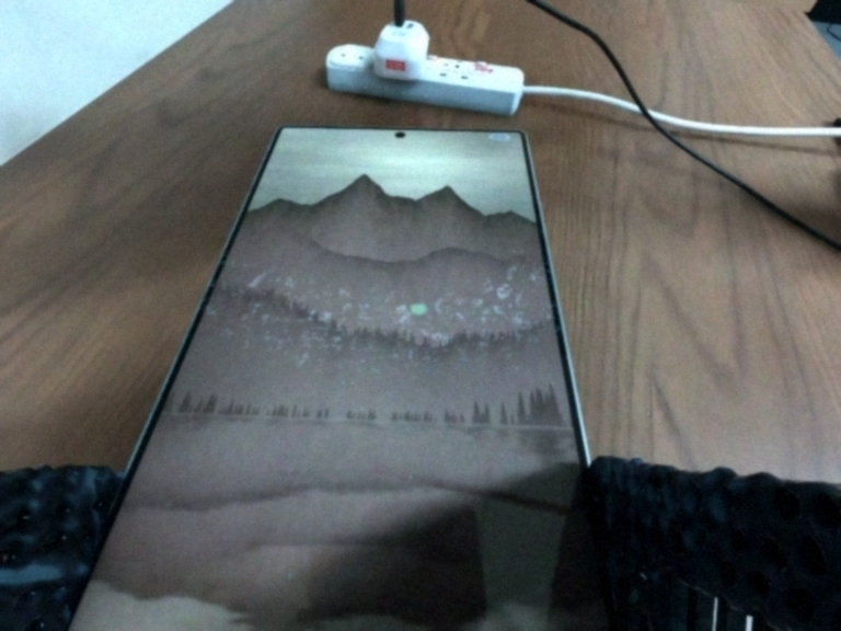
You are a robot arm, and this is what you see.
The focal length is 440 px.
* **estimated 3D distance, the white socket at pixel [358, 57] to the white power strip at pixel [456, 84]:** 10.6 centimeters
* **depth of the white socket at pixel [358, 57]:** 45.2 centimeters
* **measured depth of the black charging cable at pixel [543, 7]:** 29.7 centimeters
* **grip width for the white wall charger adapter at pixel [405, 44]:** 5.0 centimeters
* **range the black charging cable at pixel [543, 7] to the white wall charger adapter at pixel [405, 44]:** 15.7 centimeters
